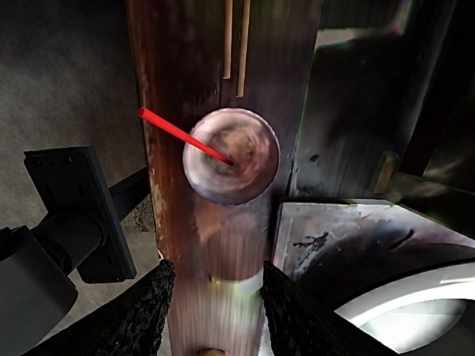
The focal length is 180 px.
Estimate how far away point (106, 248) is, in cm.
25.8
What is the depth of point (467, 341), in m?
0.33
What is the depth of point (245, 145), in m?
0.23
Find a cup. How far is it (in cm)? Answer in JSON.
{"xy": [231, 170], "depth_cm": 23.9}
